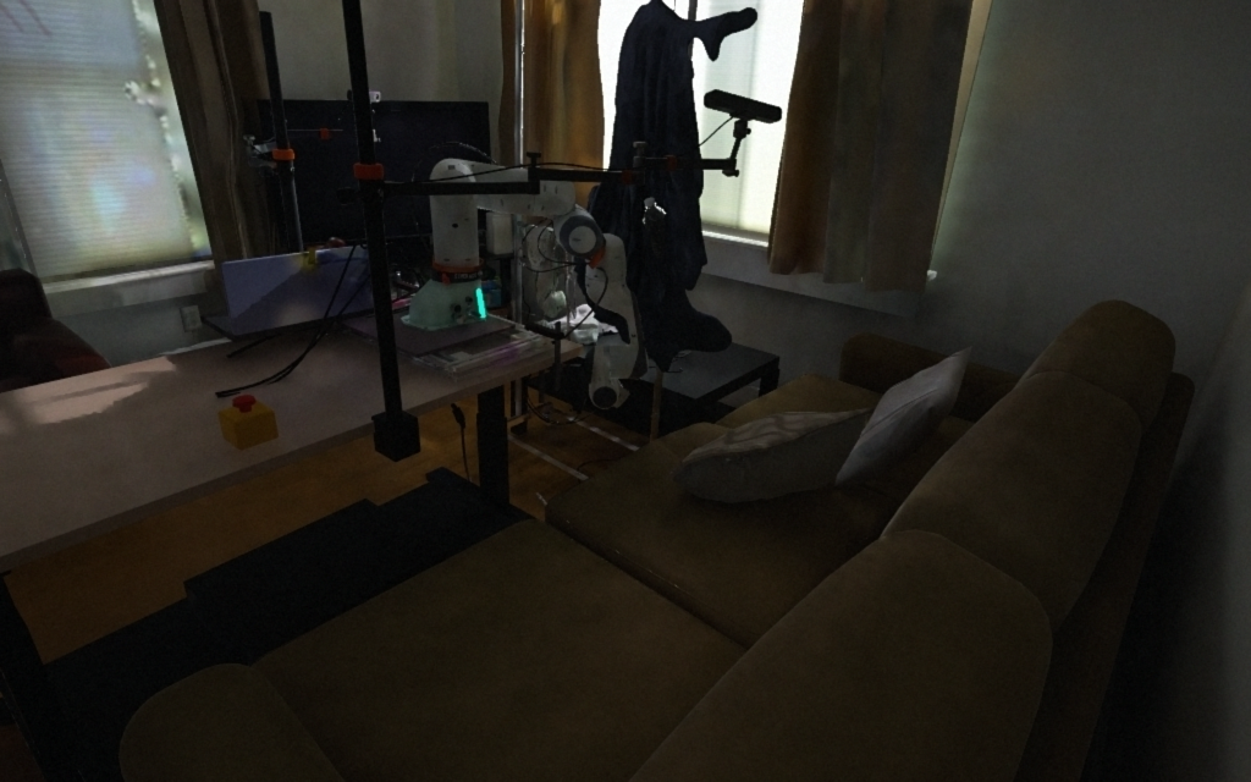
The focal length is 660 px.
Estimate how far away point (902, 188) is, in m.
2.216
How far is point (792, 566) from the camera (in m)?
1.311
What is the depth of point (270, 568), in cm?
161.8
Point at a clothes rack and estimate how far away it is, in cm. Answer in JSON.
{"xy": [518, 161], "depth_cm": 228.4}
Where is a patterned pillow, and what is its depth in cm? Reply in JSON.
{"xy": [751, 475], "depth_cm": 127.9}
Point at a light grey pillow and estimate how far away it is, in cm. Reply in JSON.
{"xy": [889, 447], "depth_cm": 151.5}
